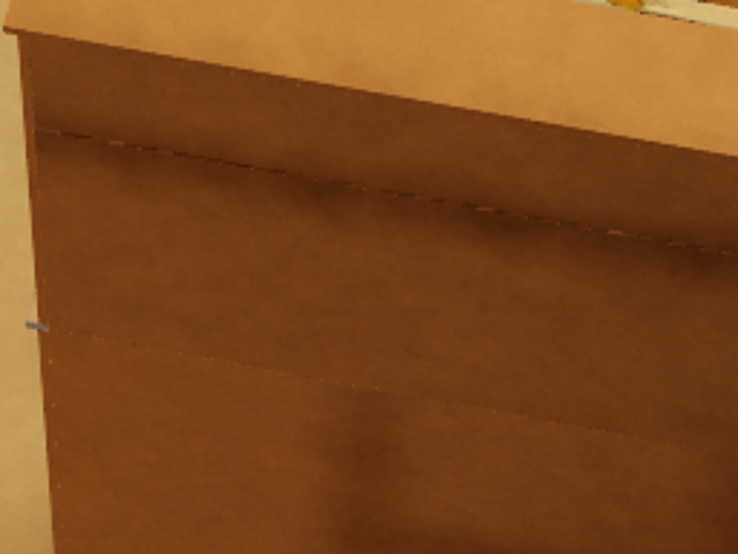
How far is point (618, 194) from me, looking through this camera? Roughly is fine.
4.2 meters.

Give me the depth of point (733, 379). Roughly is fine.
4.4 meters.

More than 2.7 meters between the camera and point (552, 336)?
Yes.

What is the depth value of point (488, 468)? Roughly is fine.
4.6 meters.

